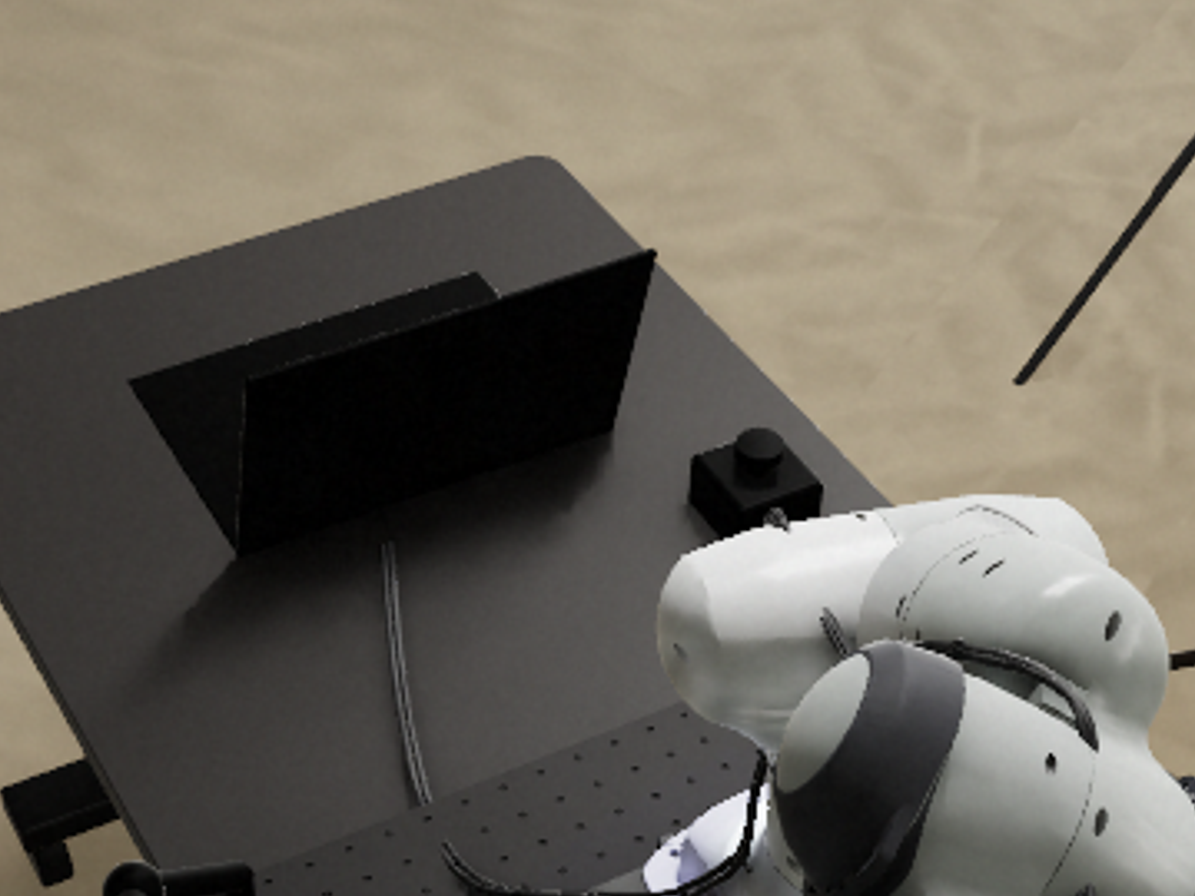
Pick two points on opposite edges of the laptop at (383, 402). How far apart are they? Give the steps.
True span ≈ 39.9 cm
Edges: (183, 469), (640, 316)
Span in the image = √((640 − 183)² + (469 − 316)²) = 482 px
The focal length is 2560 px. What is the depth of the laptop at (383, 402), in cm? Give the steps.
Distance from the camera = focal length × true span / span in the image = 2560 × 39.9 / 482 = 211.9 cm
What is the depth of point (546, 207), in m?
2.379
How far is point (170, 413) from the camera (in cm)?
214.2
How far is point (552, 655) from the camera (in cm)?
193.5
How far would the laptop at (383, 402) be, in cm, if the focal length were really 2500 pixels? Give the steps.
Distance from the camera = focal length × true span / span in the image = 2500 × 39.9 / 482 = 207.0 cm
